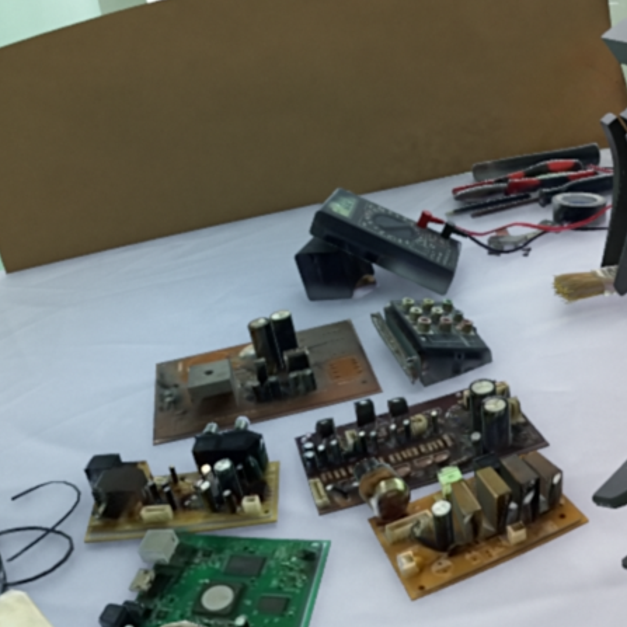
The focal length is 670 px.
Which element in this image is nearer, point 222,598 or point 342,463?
point 222,598

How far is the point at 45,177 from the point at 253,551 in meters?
0.66

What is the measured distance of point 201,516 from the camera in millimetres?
357

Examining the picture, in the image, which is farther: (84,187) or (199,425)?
(84,187)

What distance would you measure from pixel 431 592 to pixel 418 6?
27.46 inches

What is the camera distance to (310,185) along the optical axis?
2.792 feet

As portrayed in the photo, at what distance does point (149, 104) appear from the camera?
2.602 ft

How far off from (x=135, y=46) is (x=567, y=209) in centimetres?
53.7

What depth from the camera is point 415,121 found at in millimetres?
823

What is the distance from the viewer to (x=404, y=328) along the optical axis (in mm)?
456

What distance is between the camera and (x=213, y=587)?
1.015 feet

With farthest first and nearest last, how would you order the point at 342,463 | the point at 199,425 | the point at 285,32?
the point at 285,32 > the point at 199,425 > the point at 342,463

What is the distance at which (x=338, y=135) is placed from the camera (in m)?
0.83

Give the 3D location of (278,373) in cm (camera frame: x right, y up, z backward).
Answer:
(-2.5, -4.4, -48.8)

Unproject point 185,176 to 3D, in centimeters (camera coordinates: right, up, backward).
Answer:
(-16.3, 17.4, -83.5)

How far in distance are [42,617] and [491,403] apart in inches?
10.91

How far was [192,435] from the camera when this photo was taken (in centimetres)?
43.6

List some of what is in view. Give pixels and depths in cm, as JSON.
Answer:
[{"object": "dark brown circuit board", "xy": [352, 464], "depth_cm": 37.7}, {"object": "yellow circuit board", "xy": [132, 501], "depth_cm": 36.1}]
